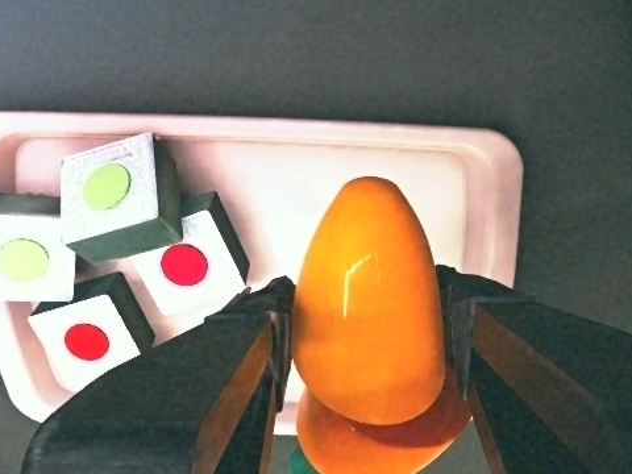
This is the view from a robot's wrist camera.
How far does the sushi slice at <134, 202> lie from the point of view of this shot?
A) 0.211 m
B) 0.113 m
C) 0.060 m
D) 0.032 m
A) 0.211 m

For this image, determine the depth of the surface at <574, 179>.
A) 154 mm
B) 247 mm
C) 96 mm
B) 247 mm

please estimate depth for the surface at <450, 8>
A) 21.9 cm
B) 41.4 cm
A) 21.9 cm

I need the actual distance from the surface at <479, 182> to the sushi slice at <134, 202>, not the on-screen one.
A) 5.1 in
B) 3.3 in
A) 5.1 in

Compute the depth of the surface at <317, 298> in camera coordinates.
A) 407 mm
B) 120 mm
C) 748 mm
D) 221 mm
B) 120 mm

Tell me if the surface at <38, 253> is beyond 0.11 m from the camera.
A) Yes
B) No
A) Yes

